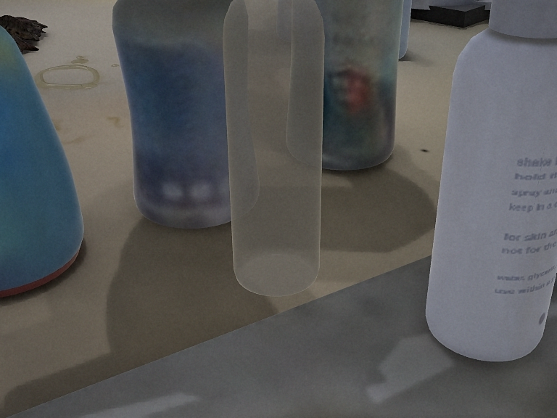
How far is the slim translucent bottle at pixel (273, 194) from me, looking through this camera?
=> About 0.187 m from the camera.
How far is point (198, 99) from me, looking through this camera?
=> About 0.365 m from the camera.
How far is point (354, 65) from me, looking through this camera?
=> About 0.432 m from the camera.
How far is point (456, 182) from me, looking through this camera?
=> About 0.192 m from the camera.
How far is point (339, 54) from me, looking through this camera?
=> About 0.429 m from the camera.
